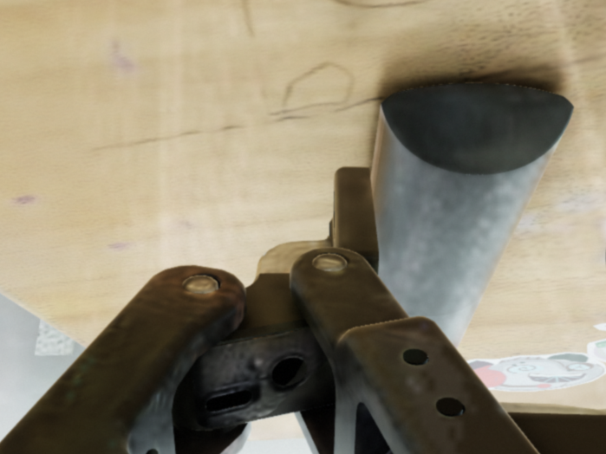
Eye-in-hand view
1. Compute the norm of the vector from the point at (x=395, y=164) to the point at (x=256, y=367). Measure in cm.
6.9
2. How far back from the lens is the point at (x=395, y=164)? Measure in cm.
17.4
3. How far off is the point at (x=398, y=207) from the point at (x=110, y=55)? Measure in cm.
6.9
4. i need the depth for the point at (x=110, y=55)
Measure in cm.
16.3
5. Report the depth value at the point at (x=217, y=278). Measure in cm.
12.0
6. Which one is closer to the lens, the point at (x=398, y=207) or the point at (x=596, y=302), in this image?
point at (x=398, y=207)
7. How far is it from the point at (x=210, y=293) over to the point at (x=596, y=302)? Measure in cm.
18.6
